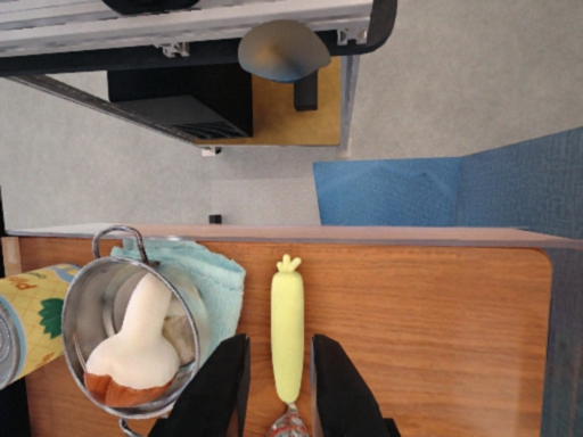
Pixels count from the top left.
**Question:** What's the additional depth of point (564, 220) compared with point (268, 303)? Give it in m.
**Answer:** Looks like 0.026 m.

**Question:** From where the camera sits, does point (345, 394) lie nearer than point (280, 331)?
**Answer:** yes

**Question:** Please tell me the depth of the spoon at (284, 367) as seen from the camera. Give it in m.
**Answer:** Maybe 0.157 m.

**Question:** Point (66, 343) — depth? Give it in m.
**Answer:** Looks like 0.161 m.

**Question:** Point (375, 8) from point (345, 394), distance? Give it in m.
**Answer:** Estimated: 0.230 m.

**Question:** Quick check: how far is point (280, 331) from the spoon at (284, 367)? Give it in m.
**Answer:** Looks like 0.024 m.

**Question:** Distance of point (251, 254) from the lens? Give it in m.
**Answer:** Its depth is about 0.170 m.

